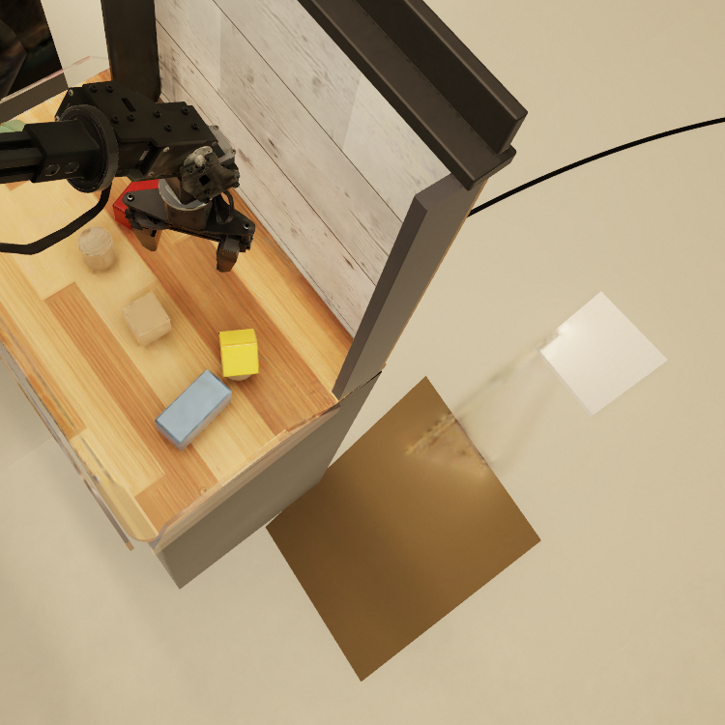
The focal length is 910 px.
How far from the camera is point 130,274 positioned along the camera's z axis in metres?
0.786

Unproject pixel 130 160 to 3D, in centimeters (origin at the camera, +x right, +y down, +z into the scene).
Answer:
(-14.0, -12.1, 53.1)

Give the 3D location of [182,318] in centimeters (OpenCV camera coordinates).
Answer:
(-15.7, -3.8, 78.1)

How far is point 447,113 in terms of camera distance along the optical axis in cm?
45.4

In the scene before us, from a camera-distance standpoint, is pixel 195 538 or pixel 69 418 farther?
pixel 195 538

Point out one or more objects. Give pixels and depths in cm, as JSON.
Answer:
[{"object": "wooden cube", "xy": [149, 318], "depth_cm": 74.6}, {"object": "yellow block", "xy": [240, 341], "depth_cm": 73.3}, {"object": "blue rectangular block", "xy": [214, 396], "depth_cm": 73.4}]

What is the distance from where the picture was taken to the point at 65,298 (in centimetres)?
77.1

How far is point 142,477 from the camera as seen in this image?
0.735 meters

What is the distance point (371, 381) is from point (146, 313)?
0.207 m

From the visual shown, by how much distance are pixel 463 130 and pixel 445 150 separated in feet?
0.050

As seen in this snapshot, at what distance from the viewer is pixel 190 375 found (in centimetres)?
76.7

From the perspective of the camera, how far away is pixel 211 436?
2.474ft

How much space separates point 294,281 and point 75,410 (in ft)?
0.713

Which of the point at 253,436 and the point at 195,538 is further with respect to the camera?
the point at 195,538

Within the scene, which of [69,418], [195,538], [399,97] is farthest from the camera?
[195,538]

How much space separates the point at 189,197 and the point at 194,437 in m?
0.222

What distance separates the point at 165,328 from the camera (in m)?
0.762

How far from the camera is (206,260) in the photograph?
80.1 centimetres
